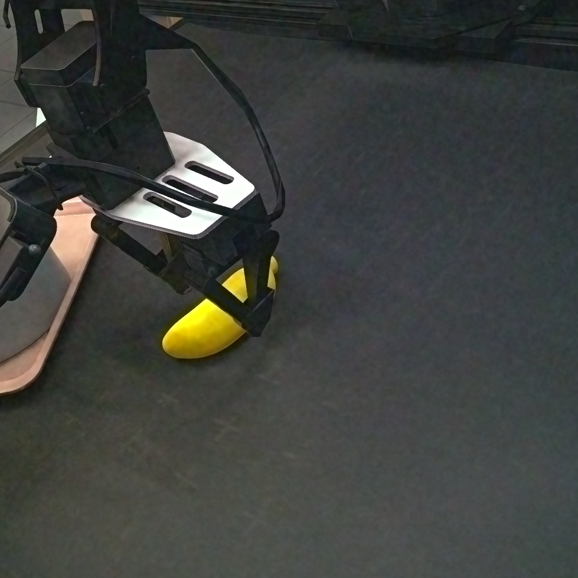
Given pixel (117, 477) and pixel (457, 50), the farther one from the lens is pixel (457, 50).
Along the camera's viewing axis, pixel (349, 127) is 67.8 centimetres out.
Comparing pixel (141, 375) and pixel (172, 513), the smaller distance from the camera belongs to pixel (172, 513).
